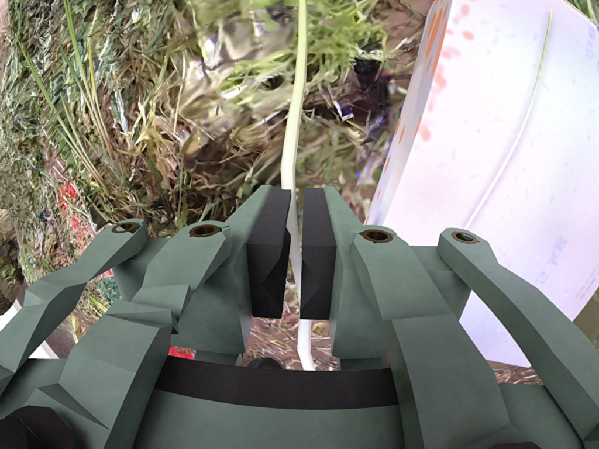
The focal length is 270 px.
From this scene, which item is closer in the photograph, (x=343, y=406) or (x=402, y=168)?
(x=343, y=406)

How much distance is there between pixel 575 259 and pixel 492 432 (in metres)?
0.34

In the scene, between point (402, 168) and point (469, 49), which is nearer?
point (469, 49)

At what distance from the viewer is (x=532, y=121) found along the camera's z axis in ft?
0.53

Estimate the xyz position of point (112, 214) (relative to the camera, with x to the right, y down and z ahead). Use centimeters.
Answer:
(-38.6, -2.1, 46.3)

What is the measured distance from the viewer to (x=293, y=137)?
0.09 meters

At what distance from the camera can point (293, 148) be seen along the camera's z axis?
94 mm

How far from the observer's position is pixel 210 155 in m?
0.38

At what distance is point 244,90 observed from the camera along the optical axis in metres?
0.36

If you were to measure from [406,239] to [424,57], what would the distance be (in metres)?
0.22

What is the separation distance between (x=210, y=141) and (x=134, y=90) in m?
0.15

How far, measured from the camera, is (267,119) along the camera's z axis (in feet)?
1.29

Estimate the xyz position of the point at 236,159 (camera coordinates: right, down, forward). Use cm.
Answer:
(-9.9, -10.1, 40.3)

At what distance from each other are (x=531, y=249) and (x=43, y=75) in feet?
2.45

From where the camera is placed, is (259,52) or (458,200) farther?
(259,52)

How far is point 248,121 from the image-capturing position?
37.7cm

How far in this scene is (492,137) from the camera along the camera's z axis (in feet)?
0.59
